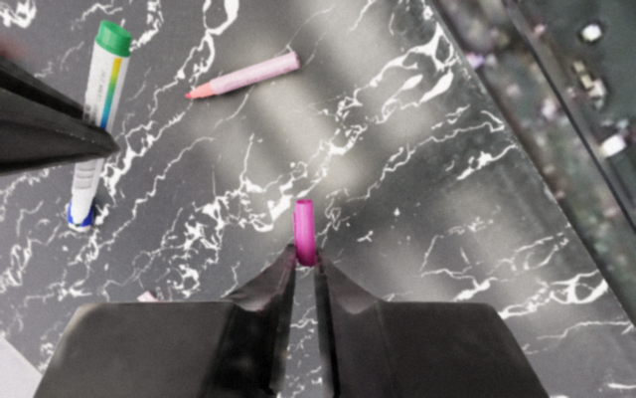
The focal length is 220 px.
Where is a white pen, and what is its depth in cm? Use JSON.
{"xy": [107, 43], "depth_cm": 8.5}
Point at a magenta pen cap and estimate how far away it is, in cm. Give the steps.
Pixel: (305, 218)
Edge pixels: (302, 199), (306, 266)
Apparent size = sqrt((306 - 302)^2 + (266 - 199)^2) = 67 px
Real size: about 4.2 cm
Distance from the camera = focal length * real size / apparent size = 220 * 4.2 / 67 = 13.8 cm
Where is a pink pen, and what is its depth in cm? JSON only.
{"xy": [278, 66], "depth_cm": 16.3}
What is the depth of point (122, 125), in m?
0.212
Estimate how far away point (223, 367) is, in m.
0.029
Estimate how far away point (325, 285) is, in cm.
9.0
